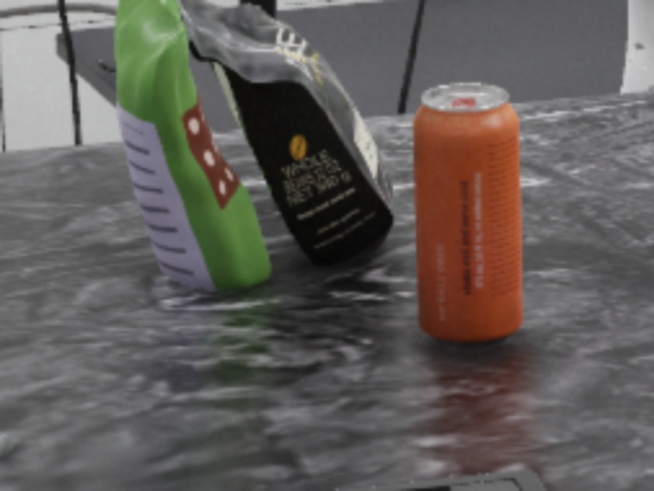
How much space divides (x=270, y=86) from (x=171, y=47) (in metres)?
0.098

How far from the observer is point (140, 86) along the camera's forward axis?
302.4 centimetres

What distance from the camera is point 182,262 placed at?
10.190 feet

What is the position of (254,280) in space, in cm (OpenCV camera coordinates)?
(-4.7, 2.3, 311.1)

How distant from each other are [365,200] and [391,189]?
0.316 ft

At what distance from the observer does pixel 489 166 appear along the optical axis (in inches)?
115.94

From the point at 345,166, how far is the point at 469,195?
18.2 centimetres

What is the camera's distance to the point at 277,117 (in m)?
3.096

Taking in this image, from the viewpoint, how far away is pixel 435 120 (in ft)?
9.660

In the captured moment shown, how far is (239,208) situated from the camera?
309.6 cm

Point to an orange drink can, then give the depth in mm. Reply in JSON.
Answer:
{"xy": [469, 195], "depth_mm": 2948}

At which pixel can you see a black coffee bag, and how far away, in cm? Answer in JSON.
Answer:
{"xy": [288, 146], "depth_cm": 310.5}

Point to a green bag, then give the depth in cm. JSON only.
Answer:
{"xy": [218, 233], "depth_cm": 307.8}

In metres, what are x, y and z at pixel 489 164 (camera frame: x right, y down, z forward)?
(0.100, -0.050, 2.944)

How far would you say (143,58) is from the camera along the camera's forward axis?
3.034m

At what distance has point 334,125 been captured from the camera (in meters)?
3.108
